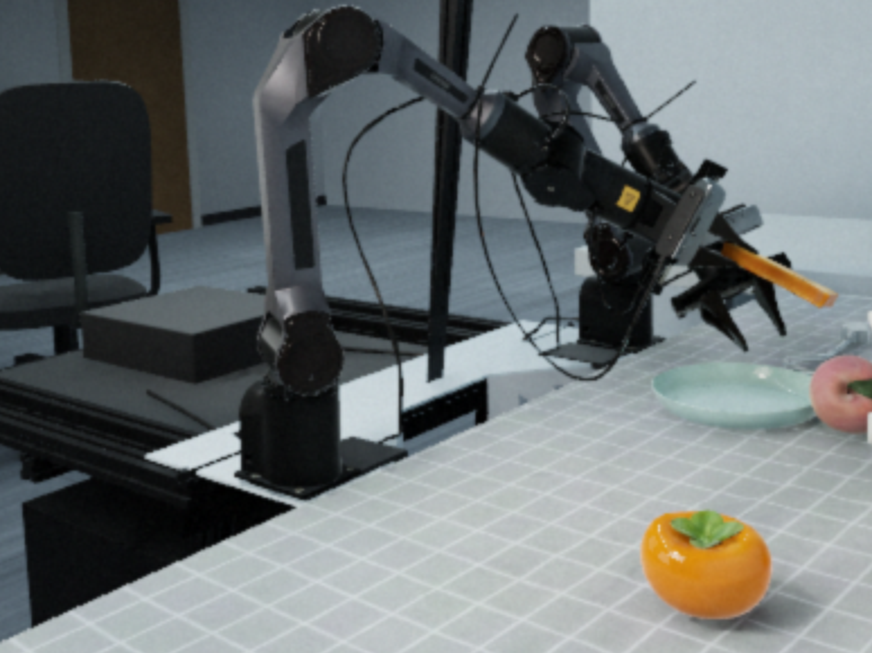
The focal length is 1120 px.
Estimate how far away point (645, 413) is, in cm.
120.0
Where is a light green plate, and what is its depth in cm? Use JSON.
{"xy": [780, 395], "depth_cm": 123.2}
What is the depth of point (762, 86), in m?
2.39
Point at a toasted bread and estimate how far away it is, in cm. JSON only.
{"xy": [780, 275], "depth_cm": 111.3}
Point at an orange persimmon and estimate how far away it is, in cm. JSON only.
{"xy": [722, 579], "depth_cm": 73.3}
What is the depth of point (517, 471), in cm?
104.5
